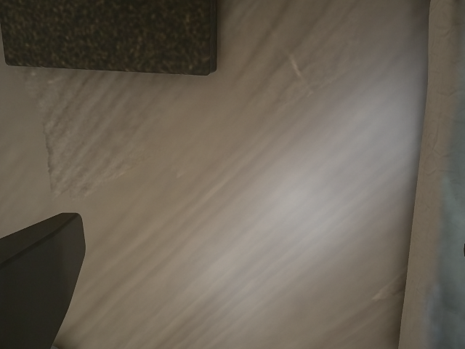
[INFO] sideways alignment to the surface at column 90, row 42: left 65 mm
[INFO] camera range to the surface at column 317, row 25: 179 mm
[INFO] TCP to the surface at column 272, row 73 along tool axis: 91 mm
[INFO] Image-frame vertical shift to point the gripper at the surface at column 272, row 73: up
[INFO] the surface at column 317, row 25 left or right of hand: right
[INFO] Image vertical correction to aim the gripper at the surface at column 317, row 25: up
